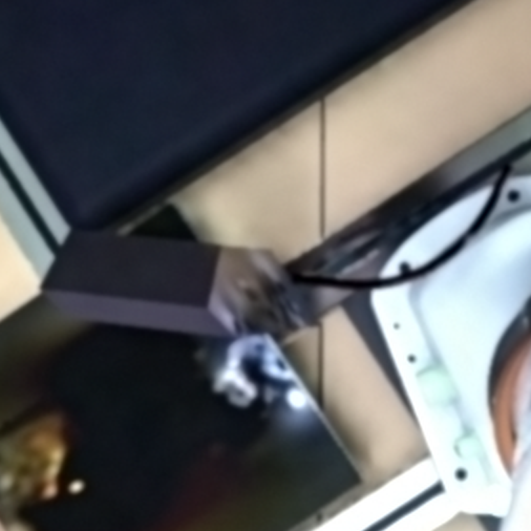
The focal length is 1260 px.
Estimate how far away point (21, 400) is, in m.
0.769
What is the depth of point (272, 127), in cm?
78.4
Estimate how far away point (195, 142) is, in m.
0.754
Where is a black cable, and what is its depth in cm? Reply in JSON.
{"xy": [344, 285], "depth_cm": 61.8}
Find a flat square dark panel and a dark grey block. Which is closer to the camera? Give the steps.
Flat square dark panel: pixel (199, 428), depth ≈ 76.4 cm
Dark grey block: pixel (123, 274), depth ≈ 65.3 cm
Depths: 65.3 < 76.4
Answer: dark grey block
